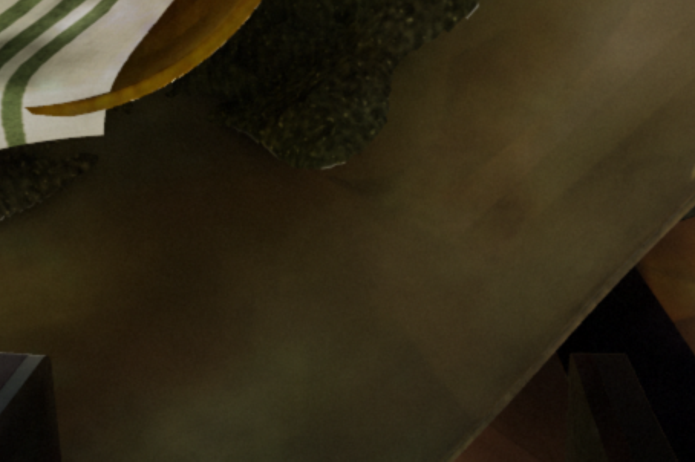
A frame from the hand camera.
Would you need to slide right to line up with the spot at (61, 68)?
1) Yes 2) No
2
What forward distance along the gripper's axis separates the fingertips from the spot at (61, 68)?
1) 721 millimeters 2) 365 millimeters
2
